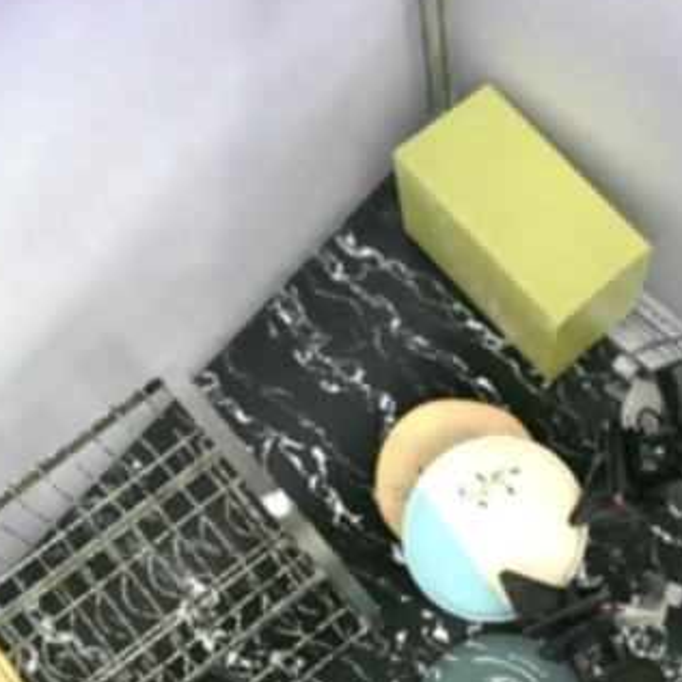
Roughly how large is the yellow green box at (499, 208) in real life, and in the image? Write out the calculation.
Actual size: about 32.9 cm
Endpoints: (425, 129), (612, 327)
Size in the image = sqrt((612 - 425)^2 + (327 - 129)^2) = 272 px
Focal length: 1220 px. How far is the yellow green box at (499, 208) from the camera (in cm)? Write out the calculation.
Depth = focal length * actual size / size in the image = 1220 * 32.9 / 272 = 147.6 cm
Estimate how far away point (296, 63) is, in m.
1.271
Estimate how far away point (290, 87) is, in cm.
129.3
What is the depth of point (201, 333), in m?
1.523
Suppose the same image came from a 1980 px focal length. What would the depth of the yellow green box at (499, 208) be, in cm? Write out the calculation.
Depth = focal length * actual size / size in the image = 1980 * 32.9 / 272 = 239.5 cm
